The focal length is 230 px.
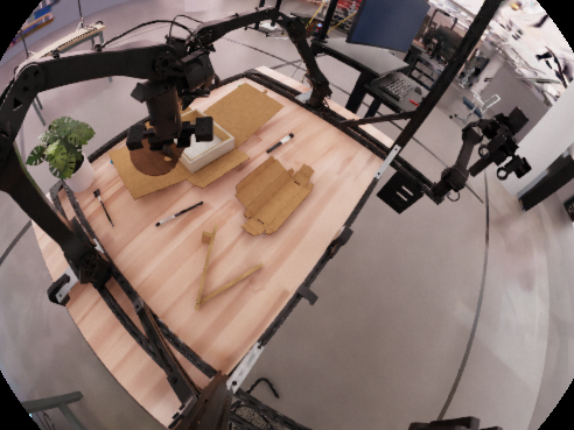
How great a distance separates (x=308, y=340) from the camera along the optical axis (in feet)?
3.84

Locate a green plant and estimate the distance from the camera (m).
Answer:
[70, 160], 0.356 m

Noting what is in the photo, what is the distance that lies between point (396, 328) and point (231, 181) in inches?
56.51

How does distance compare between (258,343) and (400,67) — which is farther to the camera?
(400,67)

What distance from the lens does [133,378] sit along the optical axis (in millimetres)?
306

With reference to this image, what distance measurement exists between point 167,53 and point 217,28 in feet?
1.10

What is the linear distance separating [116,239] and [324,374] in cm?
125.6

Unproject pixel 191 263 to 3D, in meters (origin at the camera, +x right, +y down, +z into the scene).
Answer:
(-0.212, 0.109, 0.465)

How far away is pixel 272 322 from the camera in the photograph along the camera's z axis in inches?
17.37

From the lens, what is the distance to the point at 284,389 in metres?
1.00

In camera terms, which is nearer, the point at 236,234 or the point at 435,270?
the point at 236,234

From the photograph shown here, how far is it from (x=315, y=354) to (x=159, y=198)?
1.16 metres

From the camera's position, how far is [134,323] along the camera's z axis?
1.207 ft

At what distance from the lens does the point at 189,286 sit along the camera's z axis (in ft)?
1.45

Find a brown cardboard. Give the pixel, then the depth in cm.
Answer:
[244,114], 68.9 cm

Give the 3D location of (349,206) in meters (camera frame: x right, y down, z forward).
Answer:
(0.180, -0.024, 0.635)

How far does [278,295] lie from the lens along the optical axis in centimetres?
47.3

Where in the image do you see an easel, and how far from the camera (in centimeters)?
[210, 237], 44.1 centimeters

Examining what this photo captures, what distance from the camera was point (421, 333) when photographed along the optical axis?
129.9 centimetres

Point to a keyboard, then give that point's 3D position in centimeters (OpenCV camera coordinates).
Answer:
(398, 84), at (68.1, -80.3, 110.9)

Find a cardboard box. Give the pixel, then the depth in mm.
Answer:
(275,189), 601 mm

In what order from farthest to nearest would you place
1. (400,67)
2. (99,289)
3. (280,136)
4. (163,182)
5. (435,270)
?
(435,270)
(400,67)
(280,136)
(163,182)
(99,289)
